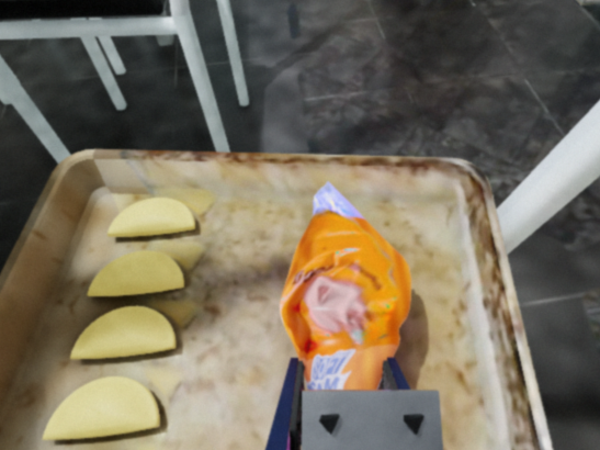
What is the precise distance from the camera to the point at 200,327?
24.8 cm

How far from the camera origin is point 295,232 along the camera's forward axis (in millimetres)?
282

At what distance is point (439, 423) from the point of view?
7.5 cm

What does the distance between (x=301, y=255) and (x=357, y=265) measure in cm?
3.3

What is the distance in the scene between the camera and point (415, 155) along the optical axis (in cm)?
88.0

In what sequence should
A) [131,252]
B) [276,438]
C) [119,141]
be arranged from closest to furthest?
[276,438] < [131,252] < [119,141]

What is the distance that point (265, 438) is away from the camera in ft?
0.698

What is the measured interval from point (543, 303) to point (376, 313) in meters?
0.639

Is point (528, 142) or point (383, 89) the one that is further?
point (383, 89)

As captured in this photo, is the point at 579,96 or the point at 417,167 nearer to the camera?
the point at 417,167

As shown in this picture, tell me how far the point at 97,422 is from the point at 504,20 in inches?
53.73

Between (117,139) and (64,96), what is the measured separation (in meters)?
0.232

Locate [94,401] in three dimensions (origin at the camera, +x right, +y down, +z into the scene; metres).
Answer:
(-0.107, 0.092, 0.214)

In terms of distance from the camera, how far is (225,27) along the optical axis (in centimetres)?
82.5

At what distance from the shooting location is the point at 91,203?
11.94 inches

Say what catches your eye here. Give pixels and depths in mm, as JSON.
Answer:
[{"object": "raw pastry", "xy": [131, 409], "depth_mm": 213}]

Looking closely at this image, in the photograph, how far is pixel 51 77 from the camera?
3.556 ft

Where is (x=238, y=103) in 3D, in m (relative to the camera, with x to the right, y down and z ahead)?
(-0.148, -0.298, 0.998)
